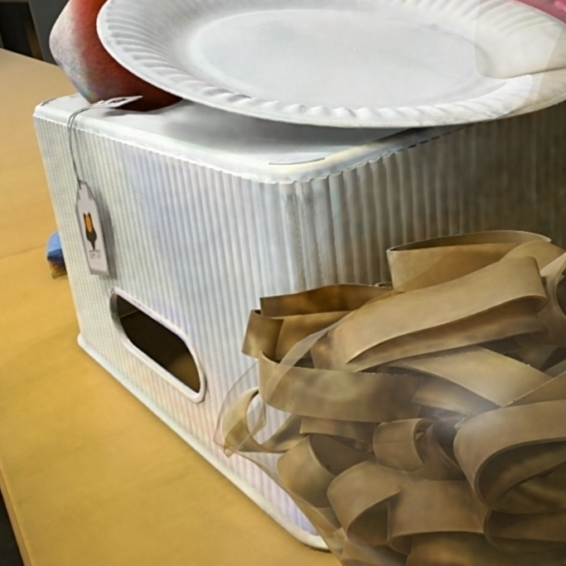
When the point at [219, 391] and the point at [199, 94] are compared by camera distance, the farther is the point at [219, 391].
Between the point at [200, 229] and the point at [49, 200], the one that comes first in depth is the point at [200, 229].
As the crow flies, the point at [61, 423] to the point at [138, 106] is 18.4 centimeters.
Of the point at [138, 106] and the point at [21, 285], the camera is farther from the point at [21, 285].
